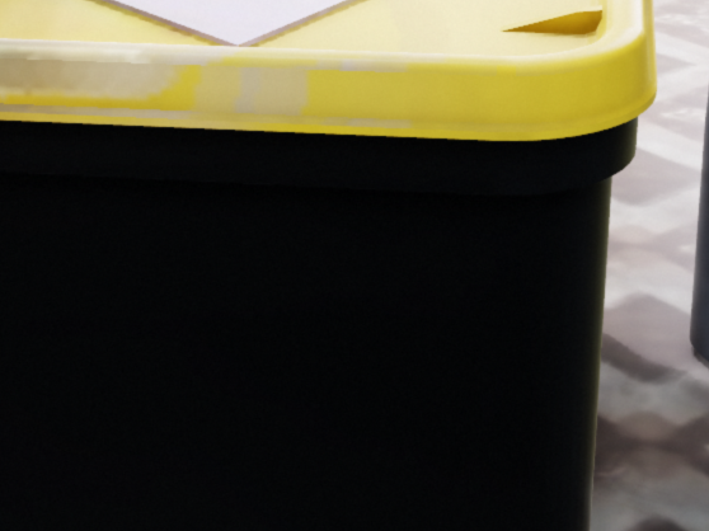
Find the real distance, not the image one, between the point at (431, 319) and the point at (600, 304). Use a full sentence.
distance from the point at (431, 319) to the point at (600, 304) is roughly 0.067 metres

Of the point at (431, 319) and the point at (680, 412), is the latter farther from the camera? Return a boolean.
True

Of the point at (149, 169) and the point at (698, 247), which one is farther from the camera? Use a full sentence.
Of the point at (698, 247) and the point at (149, 169), the one farther from the camera is the point at (698, 247).

